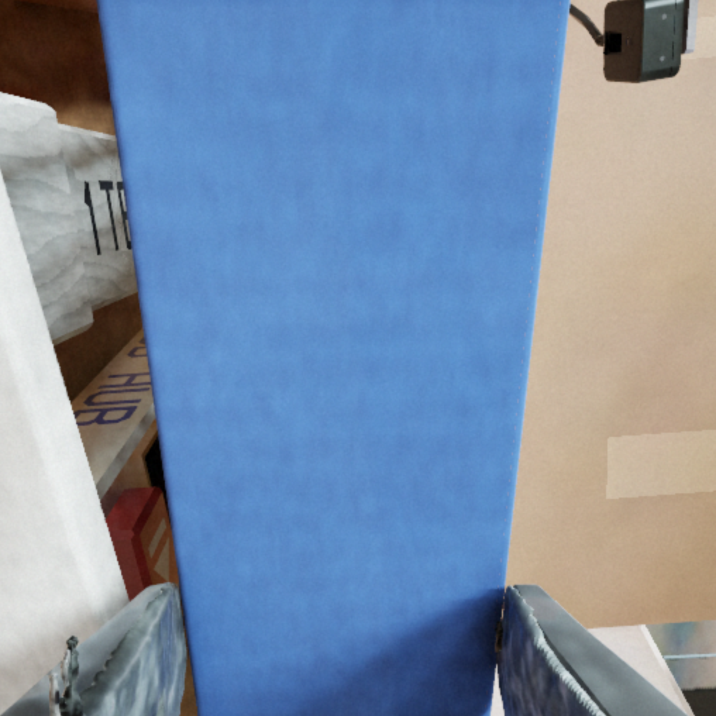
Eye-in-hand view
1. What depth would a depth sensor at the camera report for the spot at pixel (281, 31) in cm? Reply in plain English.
Approximately 6.0 cm.
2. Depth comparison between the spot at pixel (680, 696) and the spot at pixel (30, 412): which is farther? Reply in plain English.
The spot at pixel (680, 696) is more distant.
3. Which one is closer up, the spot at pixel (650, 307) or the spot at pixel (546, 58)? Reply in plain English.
The spot at pixel (546, 58) is closer.
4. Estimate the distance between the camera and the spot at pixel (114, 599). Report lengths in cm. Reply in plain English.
The depth is 9.6 cm.
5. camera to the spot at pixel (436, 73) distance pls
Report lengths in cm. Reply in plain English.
The spot at pixel (436, 73) sits about 6.2 cm away.
